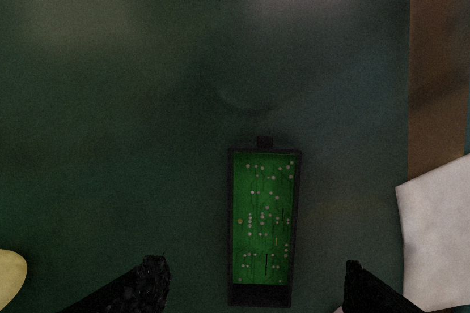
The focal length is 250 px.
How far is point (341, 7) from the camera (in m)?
0.16
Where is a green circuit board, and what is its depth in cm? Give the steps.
Pixel: (260, 180)
Edge pixels: (233, 216), (291, 218)
Size in the image = sqrt((291 - 233)^2 + (218 - 216)^2) = 58 px
Actual size ≈ 3.6 cm
Depth = focal length * actual size / size in the image = 250 * 3.6 / 58 = 15.5 cm
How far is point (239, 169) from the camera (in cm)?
14.6
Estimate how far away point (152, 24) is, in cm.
16.0
